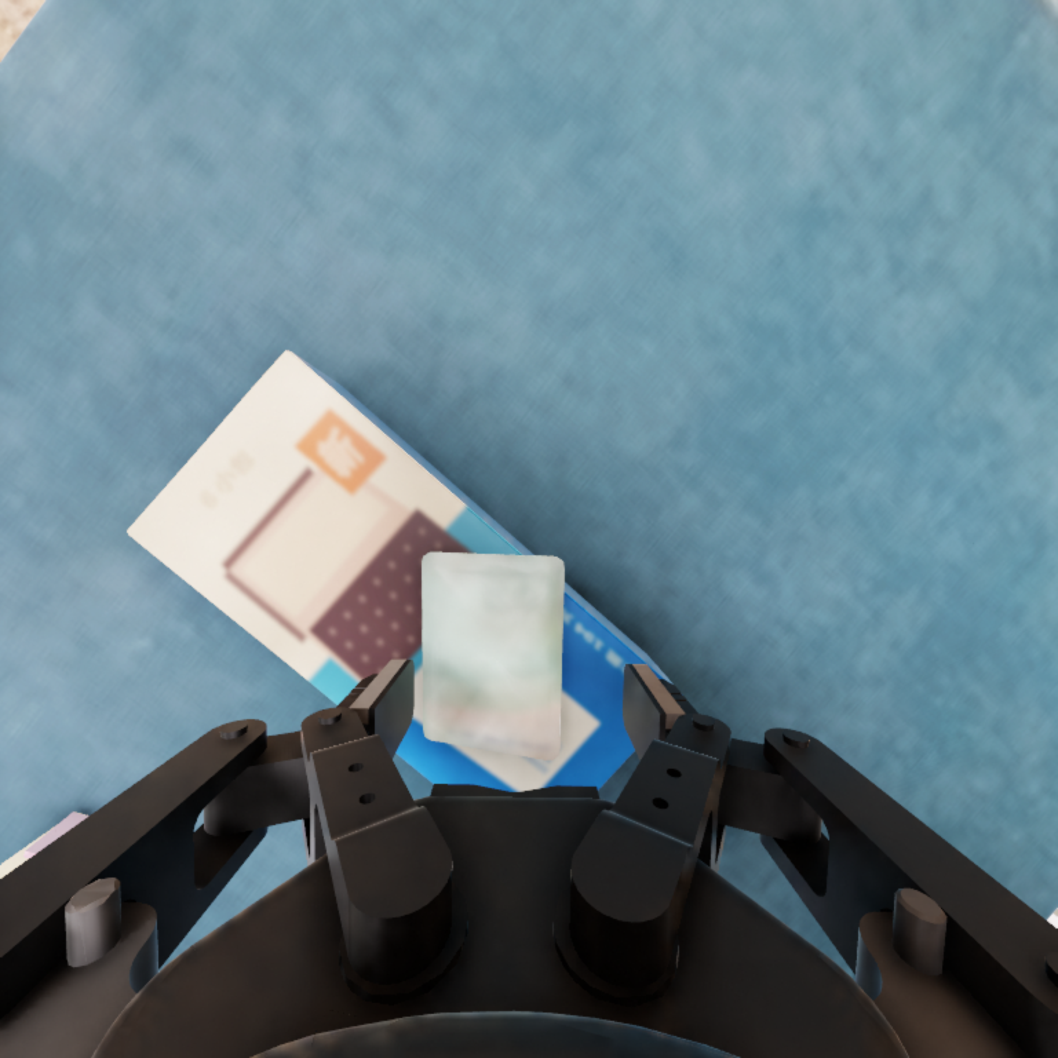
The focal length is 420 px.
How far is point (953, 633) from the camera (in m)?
0.227
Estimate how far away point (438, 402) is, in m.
0.210
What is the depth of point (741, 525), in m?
0.220
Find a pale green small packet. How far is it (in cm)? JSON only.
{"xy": [473, 606], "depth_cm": 16.3}
